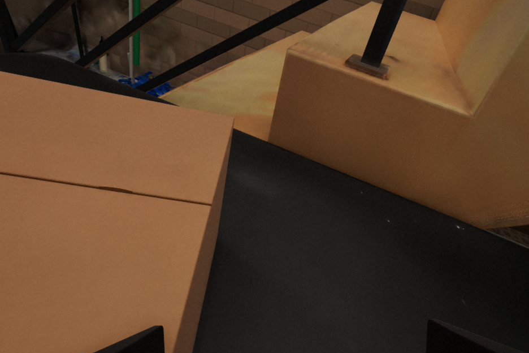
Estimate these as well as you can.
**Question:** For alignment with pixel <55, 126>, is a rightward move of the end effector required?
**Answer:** No.

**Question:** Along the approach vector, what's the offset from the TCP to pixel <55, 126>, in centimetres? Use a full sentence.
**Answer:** The fingertips would come level with pixel <55, 126> after a forward move of 12 centimetres.

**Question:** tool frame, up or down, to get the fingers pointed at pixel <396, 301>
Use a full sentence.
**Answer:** In the gripper's frame, the vertical direction toward pixel <396, 301> is down.

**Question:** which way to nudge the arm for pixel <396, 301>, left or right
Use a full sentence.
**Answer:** Pixel <396, 301> lies to the gripper's right.

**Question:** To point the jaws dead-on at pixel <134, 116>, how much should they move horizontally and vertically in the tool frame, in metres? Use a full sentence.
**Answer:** Aligning the claw with pixel <134, 116> in the gripper's own frame takes 0.13 metres left and 0.08 metres up.

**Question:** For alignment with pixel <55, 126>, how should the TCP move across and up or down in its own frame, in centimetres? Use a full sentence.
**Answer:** The in-plane displacement from the gripper axis to pixel <55, 126> amounts to 17 centimetres left and 7 centimetres up.

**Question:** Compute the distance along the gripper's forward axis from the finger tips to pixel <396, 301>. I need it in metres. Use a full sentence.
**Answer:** The along-axis distance from the fingertips to pixel <396, 301> works out to 0.26 metres.

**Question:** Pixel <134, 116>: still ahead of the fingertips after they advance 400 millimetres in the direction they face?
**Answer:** No.

